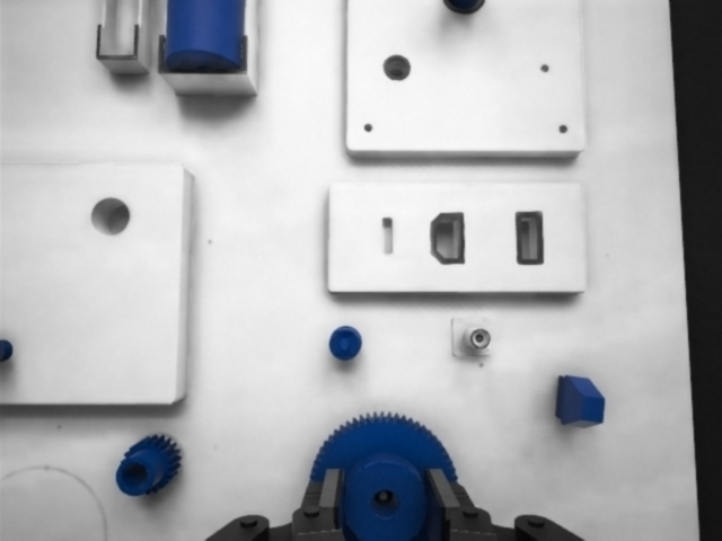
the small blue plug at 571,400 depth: 19.1 centimetres
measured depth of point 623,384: 20.9 centimetres
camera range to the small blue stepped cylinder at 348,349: 19.6 centimetres
